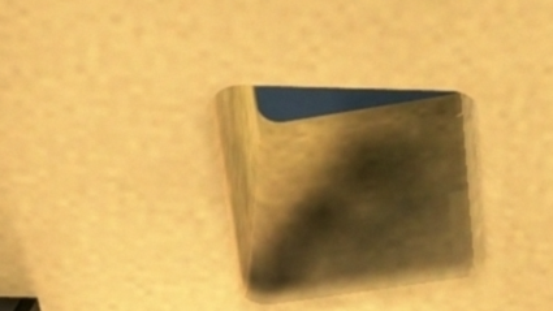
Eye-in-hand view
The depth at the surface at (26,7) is 0.106 metres.
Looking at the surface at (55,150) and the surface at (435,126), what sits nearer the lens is the surface at (55,150).
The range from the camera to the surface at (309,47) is 0.107 metres.
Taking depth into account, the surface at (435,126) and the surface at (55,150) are 0.046 metres apart.
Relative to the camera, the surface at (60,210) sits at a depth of 0.121 metres.
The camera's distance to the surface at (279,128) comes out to 0.150 metres.
